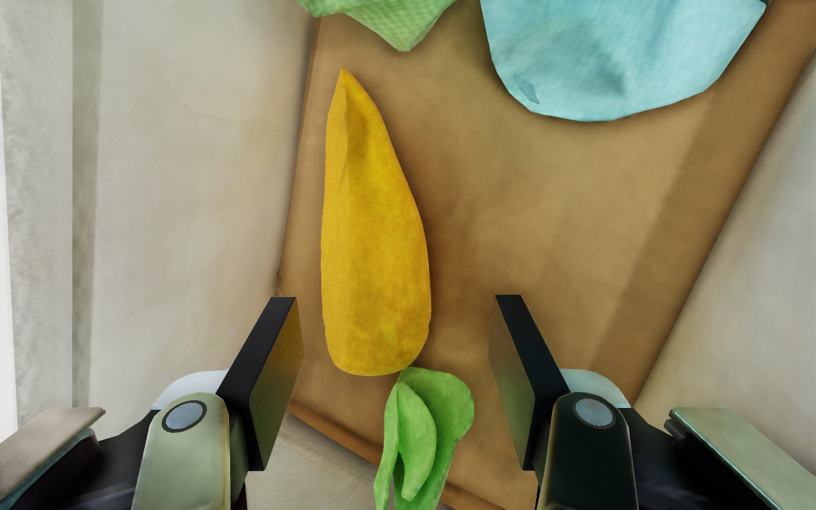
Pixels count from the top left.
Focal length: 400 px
1. Are my fingertips within 0.09 metres of the yellow carrot toy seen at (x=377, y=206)? (yes/no)
yes
2. Would the gripper still be short of pixel (x=583, y=193) after advancing 0.04 metres in the direction it points? (yes/no)
no
3. Pixel (x=205, y=180) — how far ahead of the fingertips along the approach axis?
0.022 metres
4. sideways + vertical offset from gripper axis to pixel (x=583, y=193)
right by 0.058 metres, up by 0.032 metres
5. How far to the left or right of where the gripper is pointing is pixel (x=677, y=160)?
right by 0.081 metres
